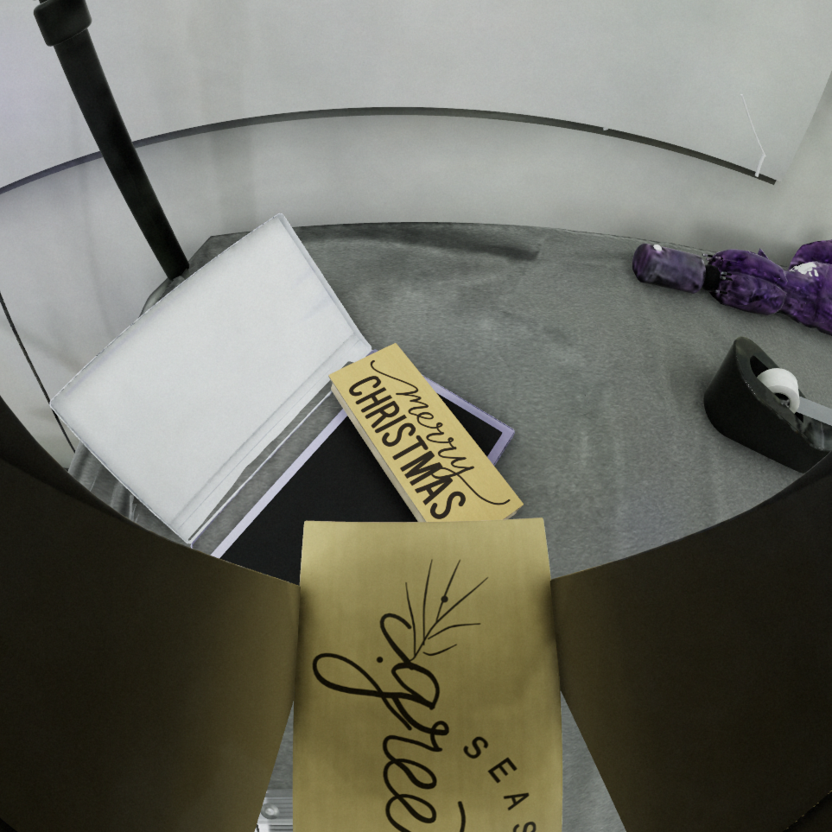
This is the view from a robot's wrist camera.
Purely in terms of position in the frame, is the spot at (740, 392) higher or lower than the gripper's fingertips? higher
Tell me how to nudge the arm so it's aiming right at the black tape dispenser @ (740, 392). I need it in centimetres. right by 25.5 cm and up by 1.0 cm
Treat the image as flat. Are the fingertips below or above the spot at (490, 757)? above
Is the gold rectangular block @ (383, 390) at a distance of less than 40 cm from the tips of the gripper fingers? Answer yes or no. yes
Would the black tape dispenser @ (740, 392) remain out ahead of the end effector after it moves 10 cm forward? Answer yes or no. yes
